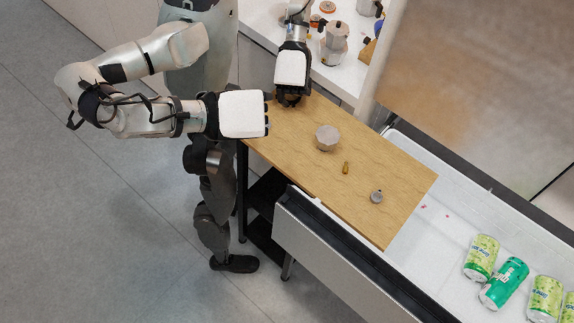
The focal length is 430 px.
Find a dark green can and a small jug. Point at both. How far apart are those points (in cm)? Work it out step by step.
Dark green can: pixel (513, 279), depth ≈ 105.6 cm
Small jug: pixel (334, 30), depth ≈ 109.1 cm
Offset across the image ≈ 76.3 cm
Depth offset = 109.1 - 105.6 = 3.5 cm
Straight-line distance = √(offset across the image² + depth offset²) = √(76.3² + 3.5²) = 76.4 cm
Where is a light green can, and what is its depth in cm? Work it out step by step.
Pixel: (479, 267)
Edge pixels: (473, 281), (489, 235)
Size in the image = √((489 - 473)² + (281 - 235)²) = 49 px
Actual size ≈ 12.6 cm
Distance from the camera = focal length × actual size / size in the image = 430 × 12.6 / 49 = 110.6 cm
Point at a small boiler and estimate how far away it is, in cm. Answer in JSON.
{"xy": [330, 137], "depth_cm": 105.0}
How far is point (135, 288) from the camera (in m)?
1.576
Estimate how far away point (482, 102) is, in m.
0.914
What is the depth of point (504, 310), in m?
1.070
